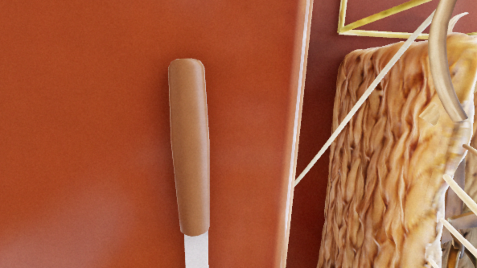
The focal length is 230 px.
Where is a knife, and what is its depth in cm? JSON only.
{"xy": [191, 215], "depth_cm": 11.1}
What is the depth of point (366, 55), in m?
0.200
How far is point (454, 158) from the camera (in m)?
0.118
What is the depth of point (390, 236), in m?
0.157
